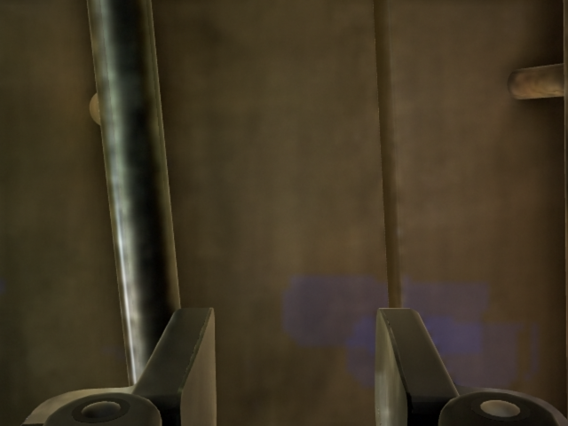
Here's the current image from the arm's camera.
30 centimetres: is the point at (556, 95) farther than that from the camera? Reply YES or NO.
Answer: NO
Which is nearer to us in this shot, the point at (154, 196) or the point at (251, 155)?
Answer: the point at (154, 196)
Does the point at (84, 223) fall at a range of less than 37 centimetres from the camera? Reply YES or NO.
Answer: YES
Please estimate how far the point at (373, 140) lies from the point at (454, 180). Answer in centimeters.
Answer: approx. 3 centimetres
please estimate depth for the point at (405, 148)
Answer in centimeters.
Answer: approx. 19 centimetres
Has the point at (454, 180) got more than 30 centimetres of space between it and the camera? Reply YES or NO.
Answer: NO
